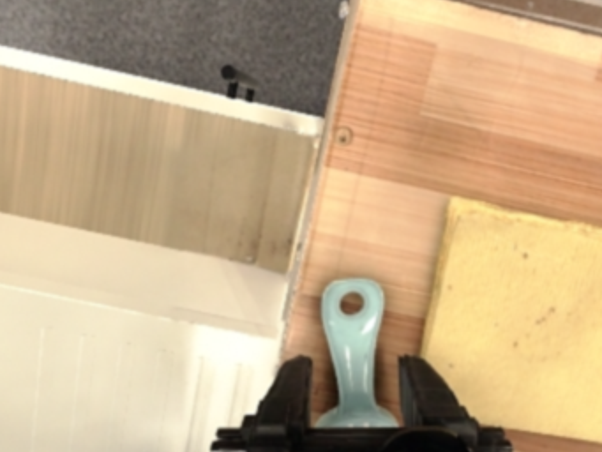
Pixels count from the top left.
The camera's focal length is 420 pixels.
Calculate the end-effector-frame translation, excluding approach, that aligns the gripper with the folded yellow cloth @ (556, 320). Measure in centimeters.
It needs 9.4 centimeters to the right and 2.2 centimeters up.
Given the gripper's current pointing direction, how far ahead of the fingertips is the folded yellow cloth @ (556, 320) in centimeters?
I'd say 1.2 centimeters.
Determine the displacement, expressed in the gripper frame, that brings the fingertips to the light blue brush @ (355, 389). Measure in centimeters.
It's 0.1 centimeters to the right, 1.0 centimeters down and 0.7 centimeters forward.
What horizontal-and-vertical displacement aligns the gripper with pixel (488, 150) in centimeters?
5.9 centimeters to the right and 10.0 centimeters up to line up with pixel (488, 150).
